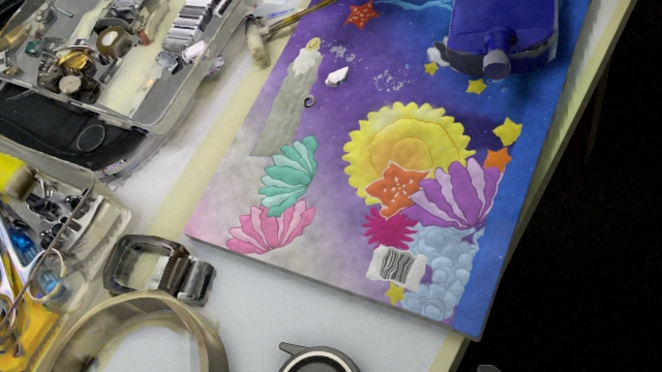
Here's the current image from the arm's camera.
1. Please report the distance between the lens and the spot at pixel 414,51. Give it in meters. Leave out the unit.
0.30
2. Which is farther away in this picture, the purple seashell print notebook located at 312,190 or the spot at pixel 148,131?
spot at pixel 148,131
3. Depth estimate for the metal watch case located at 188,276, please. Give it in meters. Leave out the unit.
0.28
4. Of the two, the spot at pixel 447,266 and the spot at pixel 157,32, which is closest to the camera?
spot at pixel 447,266
